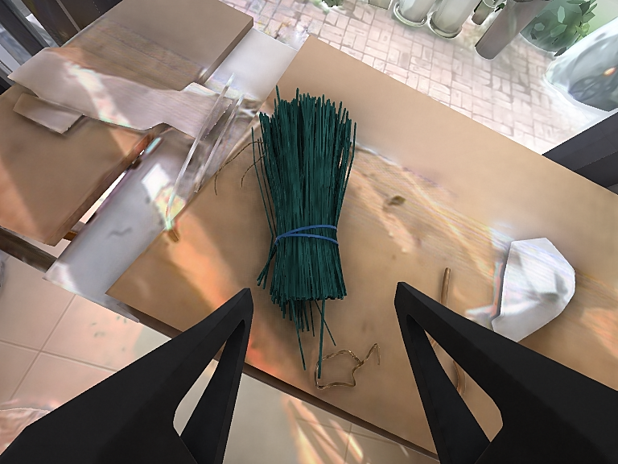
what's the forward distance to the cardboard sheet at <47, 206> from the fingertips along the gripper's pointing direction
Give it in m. Measured along the approach axis, the fingertips are short of the cardboard sheet at <47, 206> by 0.059 m.
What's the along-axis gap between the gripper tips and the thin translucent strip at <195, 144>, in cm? Ignoring sideways offset, the thin translucent strip at <195, 144> is ahead of the fingertips along the gripper's pointing direction by 10.1 cm.
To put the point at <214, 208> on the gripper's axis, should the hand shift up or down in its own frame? For pointing at the point at <214, 208>, the required vertical shift in the gripper's own frame is up.
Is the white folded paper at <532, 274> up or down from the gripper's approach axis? In the tool frame, pointing straight at the white folded paper at <532, 274> requires the gripper to move down.
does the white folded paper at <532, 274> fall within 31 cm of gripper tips Yes.
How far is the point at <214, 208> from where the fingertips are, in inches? From the end effector fingertips to the point at <214, 208> it is 4.1 in.
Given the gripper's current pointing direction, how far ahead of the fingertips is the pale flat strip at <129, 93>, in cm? Only counting the approach direction, the pale flat strip at <129, 93> is forward of the fingertip plane by 13.0 cm.
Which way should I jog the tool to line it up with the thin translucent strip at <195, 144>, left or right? For alignment with the thin translucent strip at <195, 144>, the direction of travel is left.
